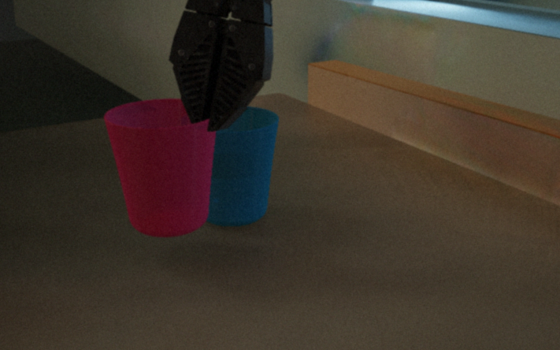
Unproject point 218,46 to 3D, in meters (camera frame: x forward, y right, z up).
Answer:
(0.461, -0.041, 0.085)

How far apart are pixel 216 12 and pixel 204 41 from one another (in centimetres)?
2.1

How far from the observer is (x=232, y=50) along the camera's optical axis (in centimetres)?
45.2

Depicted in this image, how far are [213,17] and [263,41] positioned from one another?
3.7 cm

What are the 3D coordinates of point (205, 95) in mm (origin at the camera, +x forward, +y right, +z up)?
(458, -49, 52)

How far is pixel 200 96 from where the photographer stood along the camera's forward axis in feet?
1.509

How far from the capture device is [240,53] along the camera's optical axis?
1.477ft

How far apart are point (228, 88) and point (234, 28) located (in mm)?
38

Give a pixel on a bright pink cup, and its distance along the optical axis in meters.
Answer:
(146, 160), 0.455 meters

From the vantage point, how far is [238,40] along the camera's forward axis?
449 millimetres

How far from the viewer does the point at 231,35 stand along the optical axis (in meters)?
0.450

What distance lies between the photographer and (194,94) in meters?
0.460

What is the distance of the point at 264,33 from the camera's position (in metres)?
0.445

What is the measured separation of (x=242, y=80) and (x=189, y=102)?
4.0 centimetres

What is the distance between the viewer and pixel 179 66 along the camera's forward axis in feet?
1.507
